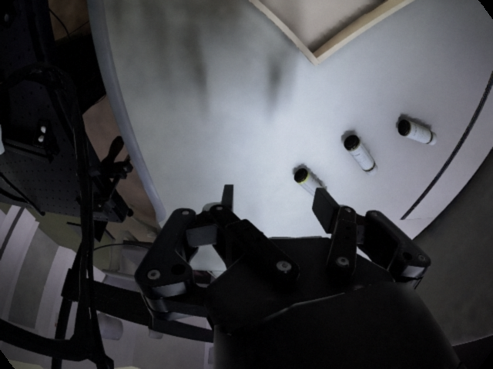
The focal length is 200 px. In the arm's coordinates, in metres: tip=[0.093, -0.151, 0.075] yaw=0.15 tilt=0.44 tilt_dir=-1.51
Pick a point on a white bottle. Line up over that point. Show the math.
White bottle: pixel (409, 131)
Going straight down, the gripper lands at: (266, 123)
Gap right in the picture ≈ 0.193 m
Gap up in the picture ≈ 0.035 m, ignoring height (the point only appears below the landing spot because of the viewpoint)
Picture right, in the arm's axes = (cos(yaw), sin(yaw)) = (cos(0.15), sin(0.15)) = (0.989, 0.149)
Picture up, in the arm's axes = (-sin(yaw), cos(yaw)) = (-0.149, 0.989)
Move = gap right * picture right + gap up * picture up = 0.193 * (0.989, 0.149) + 0.035 * (-0.149, 0.989) = (0.186, 0.063) m
Goal = tip + move = (0.093, -0.151) + (0.186, 0.063) = (0.279, -0.088) m
Length of the move = sqrt(0.186^2 + 0.063^2) = 0.196 m
Lined up before the move (within 0.02 m)? 0.196 >= 0.02, so no
